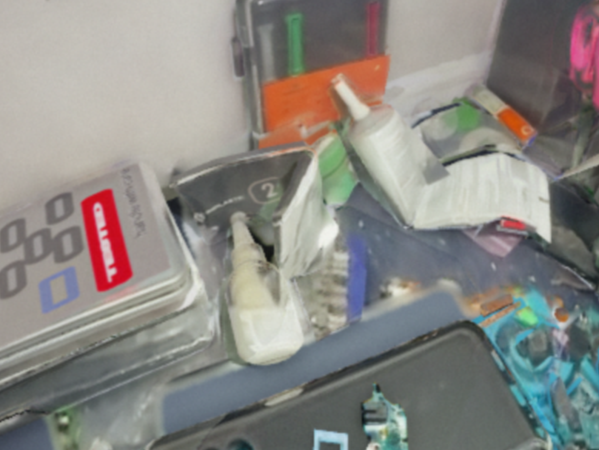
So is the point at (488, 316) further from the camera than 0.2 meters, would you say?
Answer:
Yes
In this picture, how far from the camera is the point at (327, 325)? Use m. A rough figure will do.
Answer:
0.24 meters
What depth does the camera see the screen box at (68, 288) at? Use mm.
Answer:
201 millimeters
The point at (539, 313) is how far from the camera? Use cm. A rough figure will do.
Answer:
24 centimeters
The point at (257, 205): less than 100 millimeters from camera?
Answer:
No
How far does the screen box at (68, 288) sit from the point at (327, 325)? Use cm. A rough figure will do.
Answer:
13 centimeters
